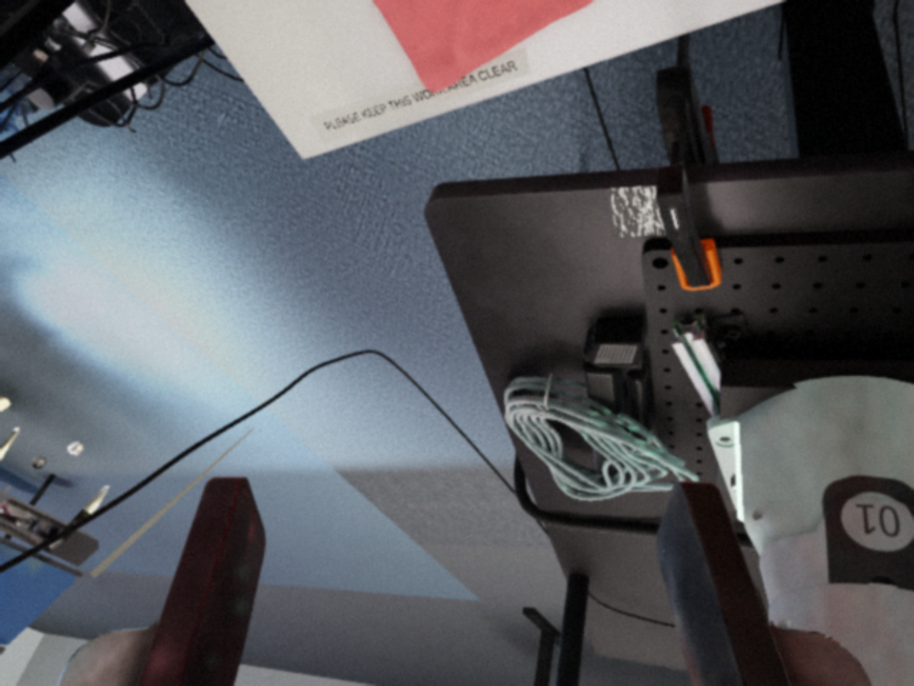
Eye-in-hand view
| lateral move to align with the surface at column 316, row 129 | left 0.111 meters |
| the surface at column 364, row 50 side relative to gripper (left/right) | left |
| tool tip to the surface at column 807, row 322 along axis | 0.294 meters |
| L/R of the surface at column 807, row 322 w.r.t. gripper | right |
| the surface at column 364, row 50 depth along approach from the fingertips | 0.394 meters |
